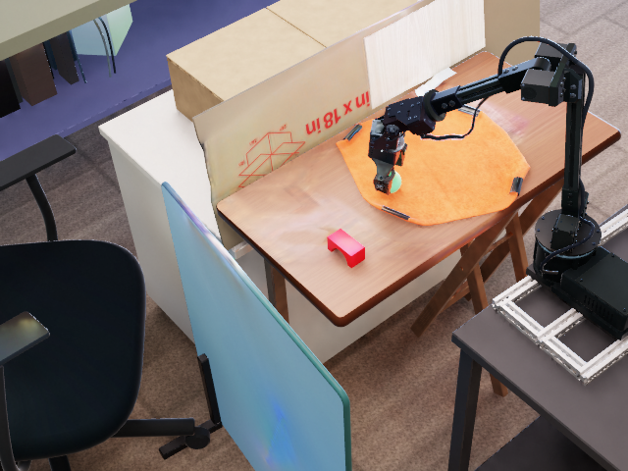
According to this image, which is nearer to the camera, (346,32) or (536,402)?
(536,402)

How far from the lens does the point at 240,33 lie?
1.94m

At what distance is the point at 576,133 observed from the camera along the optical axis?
131.4 centimetres

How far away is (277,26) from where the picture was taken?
1.95m

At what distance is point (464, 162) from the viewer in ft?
5.48

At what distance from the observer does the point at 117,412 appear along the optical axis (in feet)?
5.43

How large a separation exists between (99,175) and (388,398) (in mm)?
1117

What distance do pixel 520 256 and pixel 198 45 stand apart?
0.81m

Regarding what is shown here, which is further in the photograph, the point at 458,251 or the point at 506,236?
the point at 458,251

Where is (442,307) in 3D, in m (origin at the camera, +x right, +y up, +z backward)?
(0.285, -0.160, -2.125)

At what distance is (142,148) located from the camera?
191.2cm

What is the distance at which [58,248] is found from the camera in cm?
192.7

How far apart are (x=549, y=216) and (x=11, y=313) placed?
101.1 cm

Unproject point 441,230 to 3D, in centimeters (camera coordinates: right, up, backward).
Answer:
(20.8, 0.9, -156.0)

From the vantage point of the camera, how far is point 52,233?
198.3cm

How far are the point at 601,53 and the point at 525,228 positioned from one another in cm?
126.0

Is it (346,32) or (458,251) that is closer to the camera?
(346,32)
